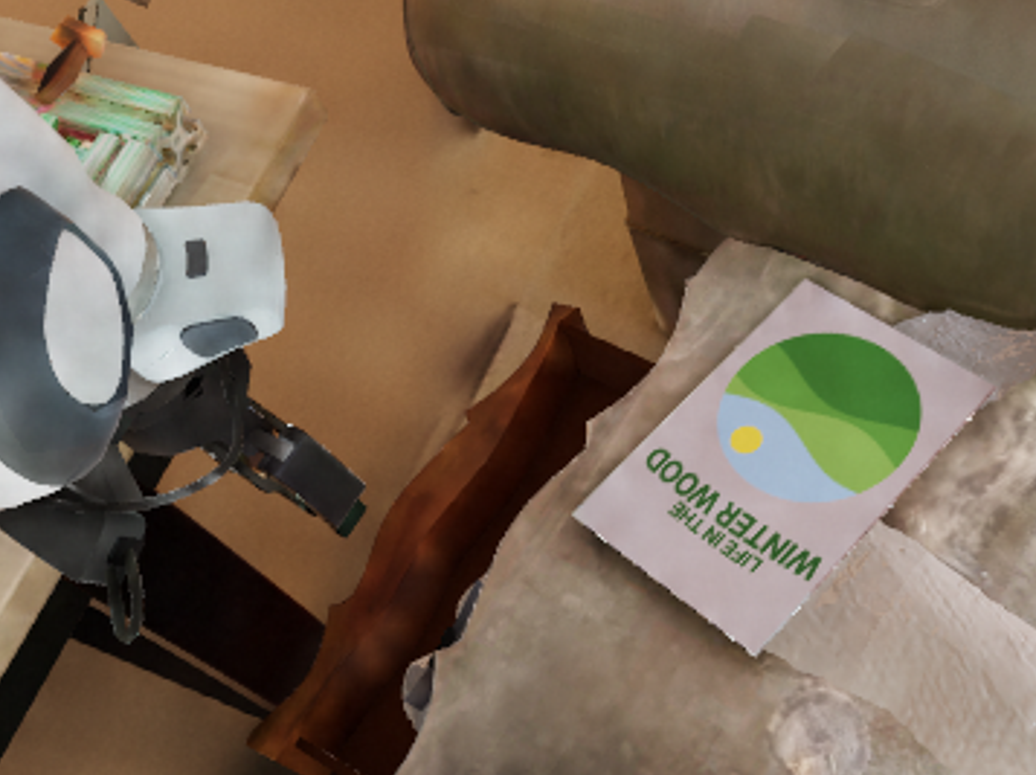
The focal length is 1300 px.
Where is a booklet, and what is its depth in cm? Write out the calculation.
Pixel: (784, 462)
Edges: (663, 586), (893, 330)
Apparent size = sqrt((893 - 663)^2 + (586 - 330)^2) = 344 px
Physical size ≈ 22.7 cm
Distance from the camera = focal length * physical size / apparent size = 1300 * 22.7 / 344 = 85.8 cm
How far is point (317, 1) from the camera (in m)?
1.885
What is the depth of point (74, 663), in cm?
148.6
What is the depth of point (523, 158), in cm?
168.9
